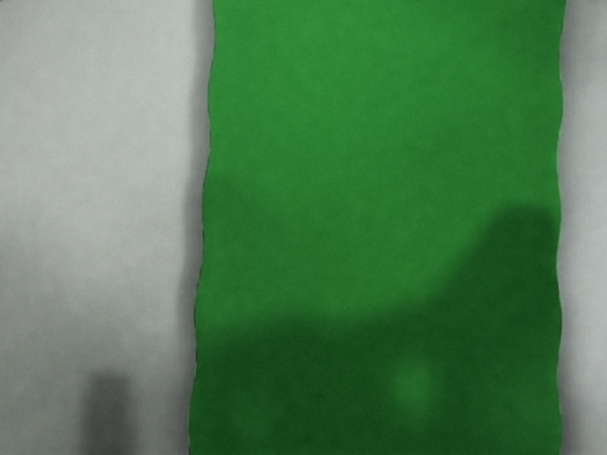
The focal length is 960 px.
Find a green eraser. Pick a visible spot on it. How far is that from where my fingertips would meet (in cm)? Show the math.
Where the fingertips would meet: pixel (330, 232), depth ~ 11.0 cm
Green eraser: pixel (349, 312), depth ~ 14.3 cm
Ahead = object depth - fingertip depth = 14.3 - 11.0 = 3.3 cm
Right of the fingertips ~ 0.1 cm
Down from the fingertips ~ 1.6 cm
Distance = sqrt(ahead**2 + right**2 + down**2) = sqrt(3.3**2 + 0.1**2 + 1.6**2) = 3.7 cm
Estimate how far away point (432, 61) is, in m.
0.147
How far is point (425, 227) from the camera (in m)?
0.145
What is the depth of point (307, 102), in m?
0.147
